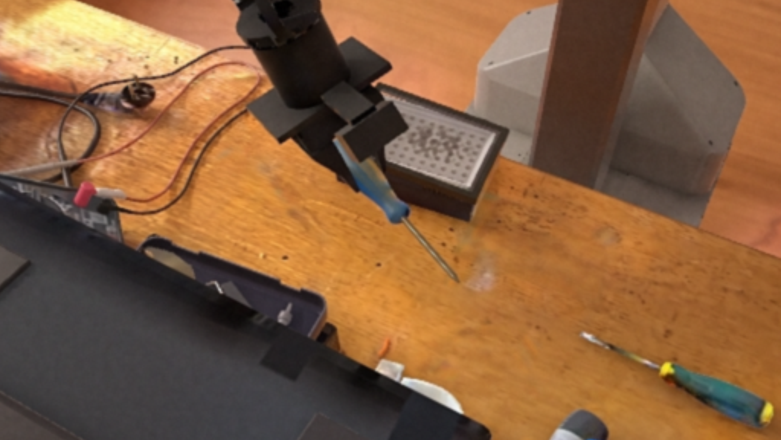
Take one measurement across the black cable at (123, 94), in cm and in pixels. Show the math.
Physical size ≈ 7.4 cm
Opposite edges: (85, 94), (155, 94)
Size in pixels = 155 - 85 = 70 px
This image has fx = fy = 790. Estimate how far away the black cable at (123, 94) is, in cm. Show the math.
Depth = focal length * physical size / size in pixels = 790 * 7.4 / 70 = 83.5 cm
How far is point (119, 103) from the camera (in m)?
0.813
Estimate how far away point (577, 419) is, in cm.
60.6
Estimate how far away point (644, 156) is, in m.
1.446
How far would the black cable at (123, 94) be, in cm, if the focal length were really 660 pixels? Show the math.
Depth = focal length * physical size / size in pixels = 660 * 7.4 / 70 = 69.8 cm
